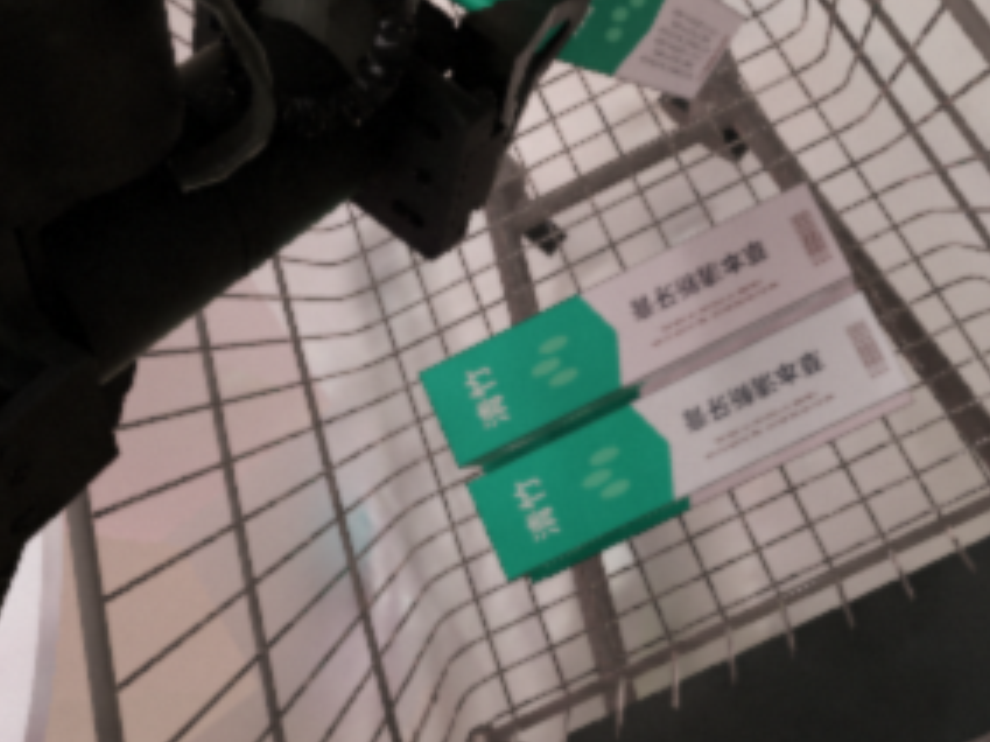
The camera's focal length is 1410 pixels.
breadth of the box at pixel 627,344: 56 millimetres.
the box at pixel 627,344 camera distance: 704 millimetres.
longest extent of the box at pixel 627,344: 218 millimetres.
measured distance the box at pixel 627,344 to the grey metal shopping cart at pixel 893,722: 218 millimetres.
